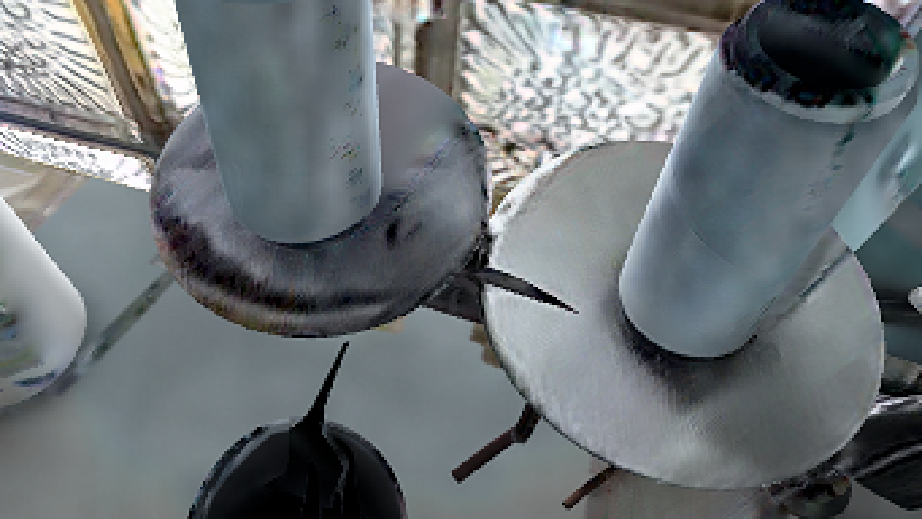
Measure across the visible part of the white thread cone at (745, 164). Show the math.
True size ≈ 3.9 cm
Edges: (684, 121), (829, 225)
Apparent size = √((829 − 684)² + (225 − 121)²) = 178 px
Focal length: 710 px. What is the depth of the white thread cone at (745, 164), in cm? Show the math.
Distance = focal length × true size / apparent size = 710 × 3.9 / 178 = 15.6 cm
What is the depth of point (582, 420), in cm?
20.3
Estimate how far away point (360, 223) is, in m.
0.246
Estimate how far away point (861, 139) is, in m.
0.131
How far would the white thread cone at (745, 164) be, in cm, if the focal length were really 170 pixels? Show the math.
Distance = focal length × true size / apparent size = 170 × 3.9 / 178 = 3.7 cm
